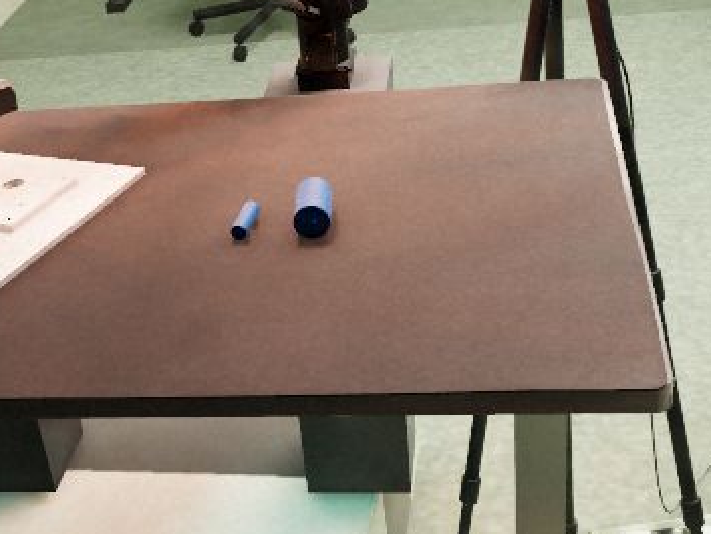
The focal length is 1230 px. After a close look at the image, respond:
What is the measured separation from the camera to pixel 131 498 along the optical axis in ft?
5.488

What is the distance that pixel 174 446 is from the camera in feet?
5.818

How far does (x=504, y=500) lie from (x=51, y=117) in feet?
3.463

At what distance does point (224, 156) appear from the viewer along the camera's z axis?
126.9 centimetres

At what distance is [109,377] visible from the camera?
917 mm

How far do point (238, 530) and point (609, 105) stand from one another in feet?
2.377

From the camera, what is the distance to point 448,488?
2.108 m

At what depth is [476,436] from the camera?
159.5 centimetres

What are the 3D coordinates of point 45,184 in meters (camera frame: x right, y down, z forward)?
(-0.308, -0.081, 1.207)

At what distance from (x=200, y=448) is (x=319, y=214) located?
778mm

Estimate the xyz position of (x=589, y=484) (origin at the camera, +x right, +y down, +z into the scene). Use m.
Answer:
(0.393, 0.370, 2.091)

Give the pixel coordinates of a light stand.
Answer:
[546,7]

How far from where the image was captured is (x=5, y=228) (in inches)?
44.81

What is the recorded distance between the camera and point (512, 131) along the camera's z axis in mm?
1258

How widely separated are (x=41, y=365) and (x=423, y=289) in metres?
0.310
